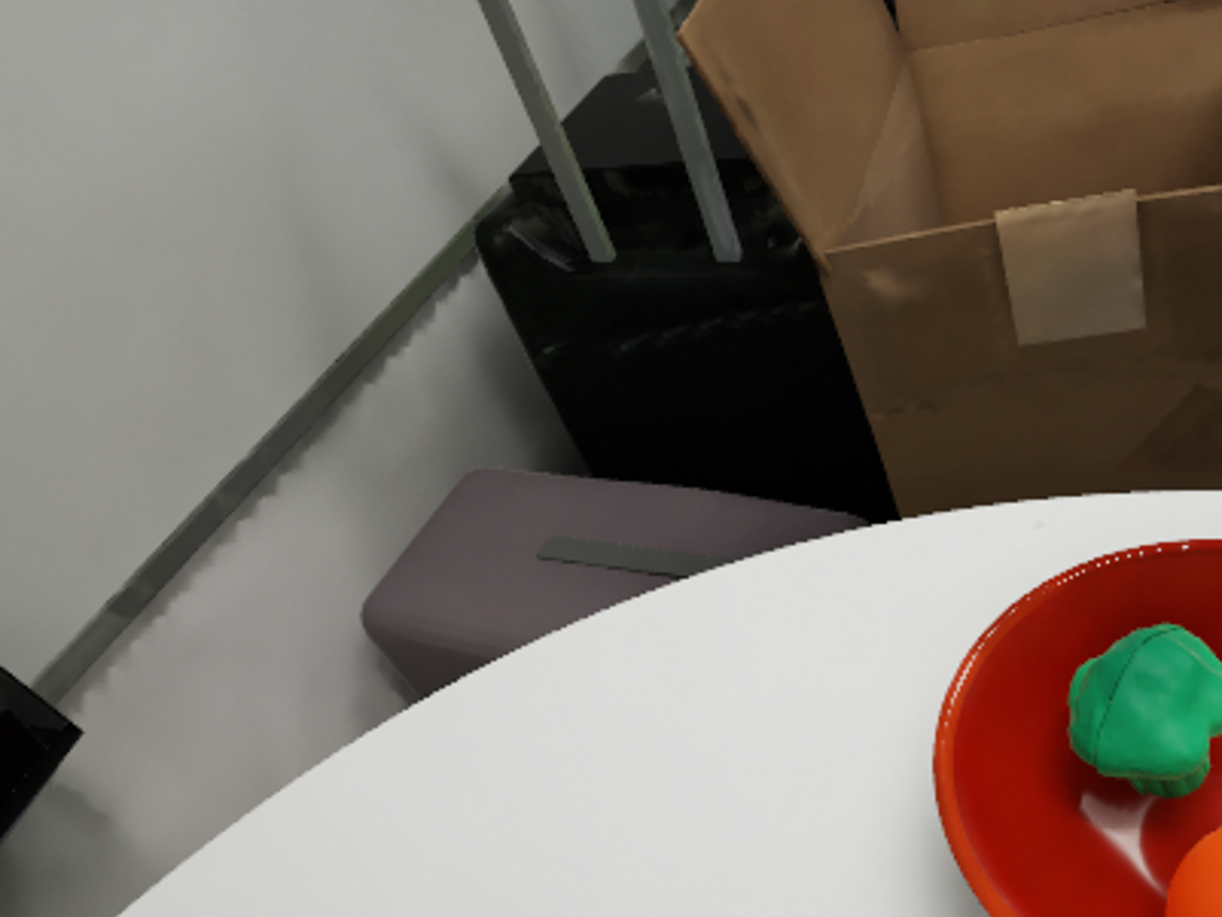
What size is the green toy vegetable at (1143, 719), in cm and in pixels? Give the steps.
Physical size: about 5.0 cm
Endpoints: (1111, 776), (1191, 637)
Apparent size = sqrt((1191 - 1111)^2 + (776 - 637)^2) = 160 px
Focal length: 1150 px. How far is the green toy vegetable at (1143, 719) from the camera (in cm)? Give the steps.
Depth = focal length * physical size / apparent size = 1150 * 5.0 / 160 = 35.9 cm
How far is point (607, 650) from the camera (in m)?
0.483
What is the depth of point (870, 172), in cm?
66.5
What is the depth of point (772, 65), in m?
0.574
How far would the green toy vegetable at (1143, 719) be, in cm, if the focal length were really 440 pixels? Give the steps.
Depth = focal length * physical size / apparent size = 440 * 5.0 / 160 = 13.8 cm
